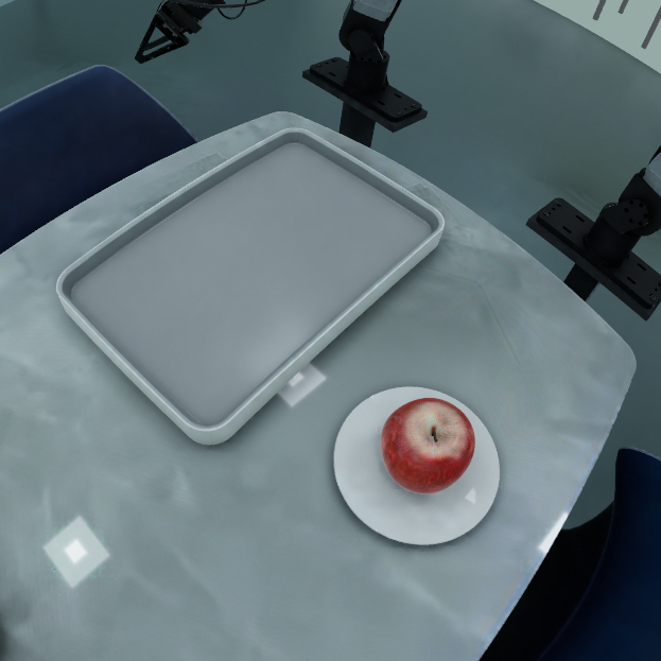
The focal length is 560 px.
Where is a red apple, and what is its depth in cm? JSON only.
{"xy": [445, 445], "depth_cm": 45.1}
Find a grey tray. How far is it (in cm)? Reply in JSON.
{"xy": [192, 275], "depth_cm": 56.0}
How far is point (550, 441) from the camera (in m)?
0.560
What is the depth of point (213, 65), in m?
2.027
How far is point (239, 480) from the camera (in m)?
0.480
